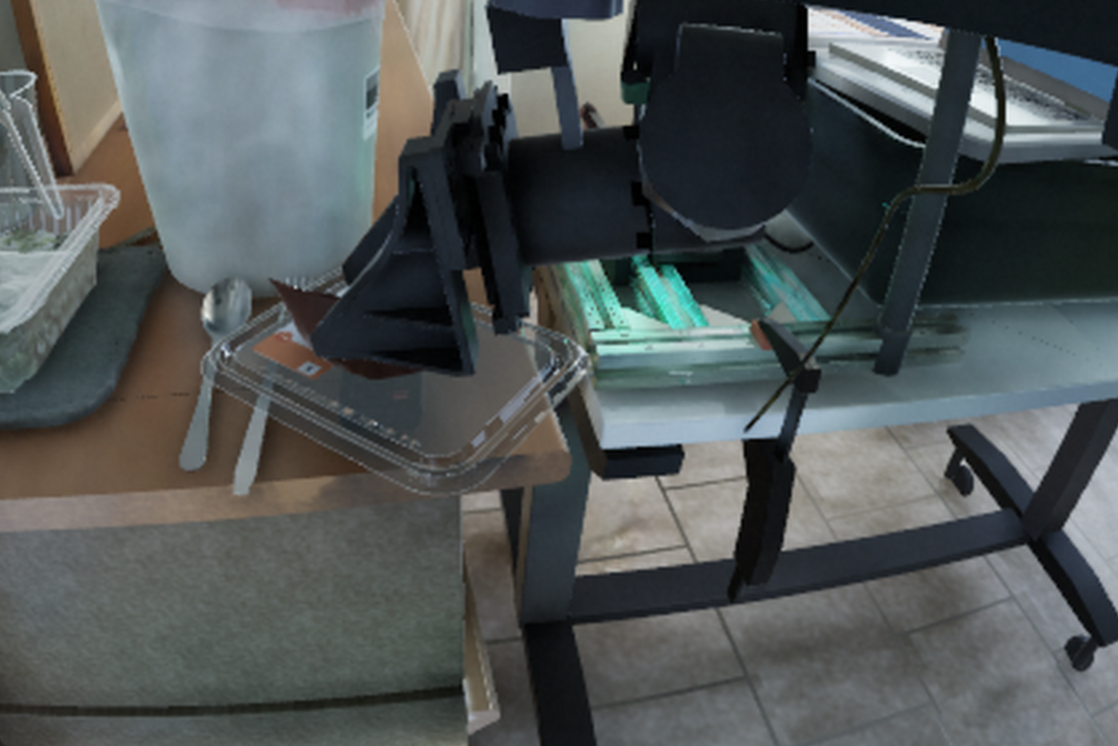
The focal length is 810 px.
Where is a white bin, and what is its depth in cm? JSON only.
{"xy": [287, 110], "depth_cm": 47.5}
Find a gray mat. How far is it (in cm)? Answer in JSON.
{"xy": [100, 351], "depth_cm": 47.2}
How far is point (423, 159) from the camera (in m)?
0.29
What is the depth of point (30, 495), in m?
0.38
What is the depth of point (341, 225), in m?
0.55
